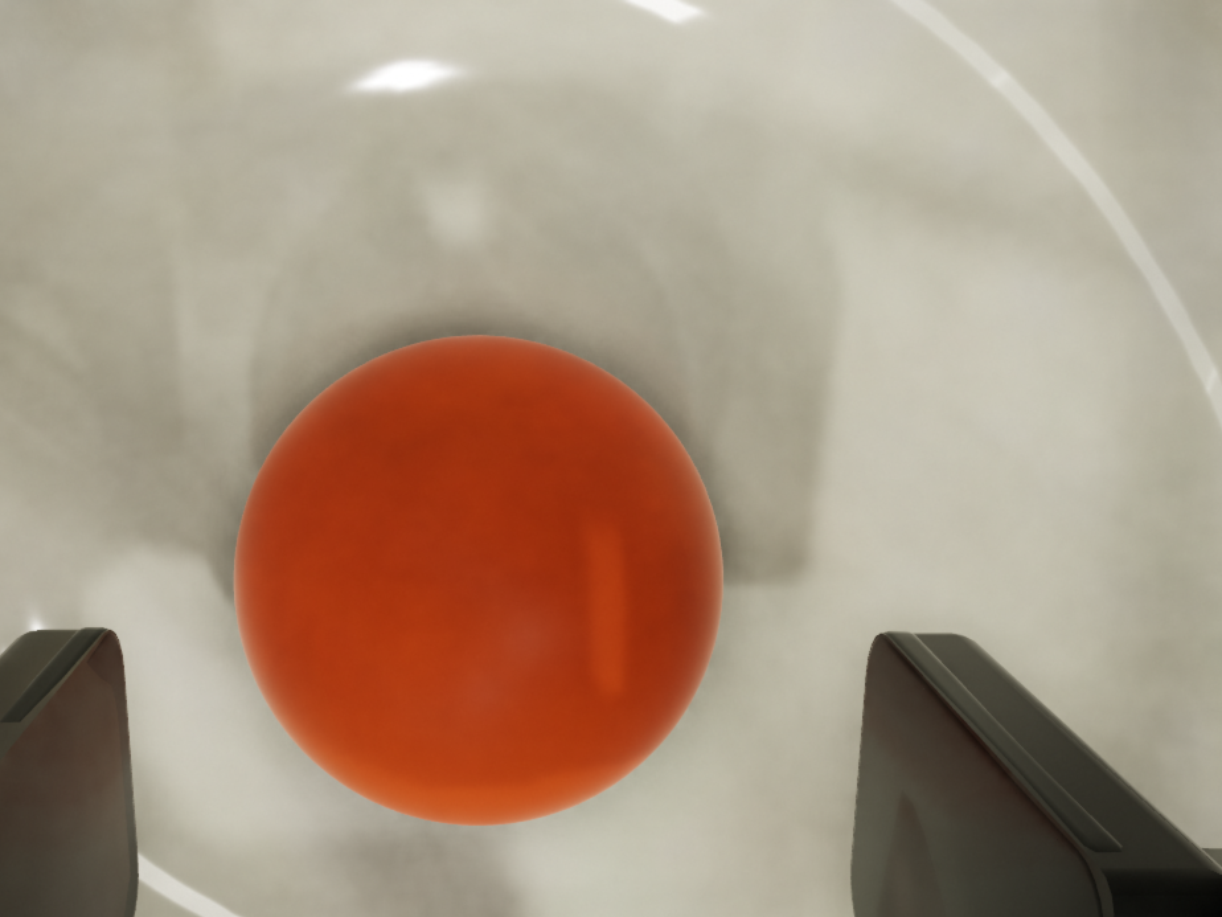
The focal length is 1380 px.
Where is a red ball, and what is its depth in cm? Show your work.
Pixel: (565, 564)
Edges: (478, 335), (478, 825)
Size in the image = 825 - 335 = 490 px
True size ≈ 3.7 cm
Distance from the camera = focal length × true size / size in the image = 1380 × 3.7 / 490 = 10.4 cm
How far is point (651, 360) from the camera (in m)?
0.125
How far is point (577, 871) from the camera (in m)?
0.139
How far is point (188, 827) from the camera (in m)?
0.136
